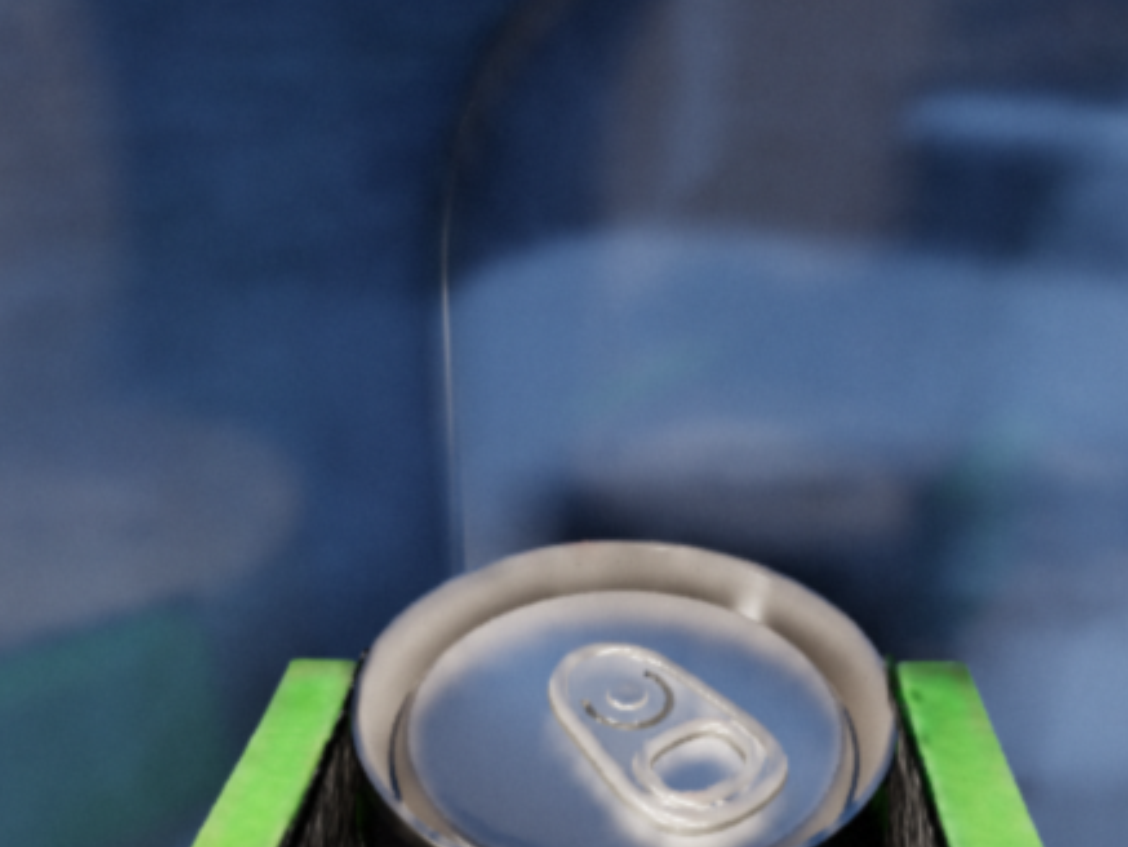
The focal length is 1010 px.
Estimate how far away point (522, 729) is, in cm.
9.6
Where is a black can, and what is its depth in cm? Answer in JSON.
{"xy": [698, 806], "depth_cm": 8.7}
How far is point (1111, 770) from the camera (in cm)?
11.8
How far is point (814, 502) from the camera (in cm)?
11.5
